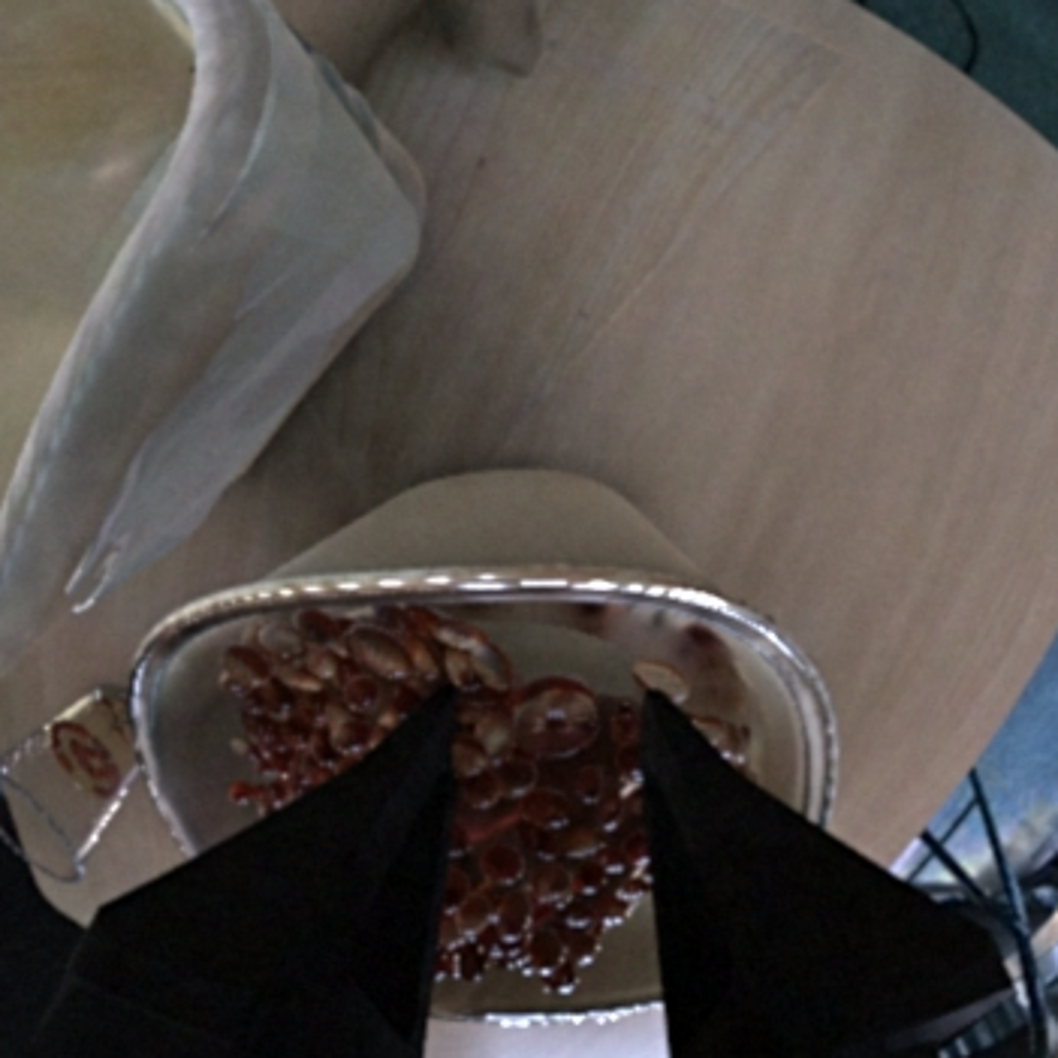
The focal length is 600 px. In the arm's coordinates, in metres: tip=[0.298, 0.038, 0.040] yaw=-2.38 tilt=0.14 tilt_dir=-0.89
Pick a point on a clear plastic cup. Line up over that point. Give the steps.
Clear plastic cup: at (28, 788)
Spot straight below the gripper: (551, 698)
Offset right in the image ≈ -0.215 m
Offset up in the image ≈ -0.096 m
Image right, in the arm's axes = (cos(yaw), sin(yaw)) = (cos(-2.38), sin(-2.38)) = (-0.724, -0.690)
Image up, in the arm's axes = (-sin(yaw), cos(yaw)) = (0.690, -0.724)
Move = offset right · image right + offset up · image up = -0.215 · (-0.724, -0.690) + (-0.096) · (0.690, -0.724) = (0.089, 0.218) m
Target = tip + move = (0.298, 0.038) + (0.089, 0.218) = (0.387, 0.256) m
Distance to move = √(0.089² + 0.218²) = 0.235 m
Lined up already (within 0.02 m)? 0.235 ≥ 0.02, so no
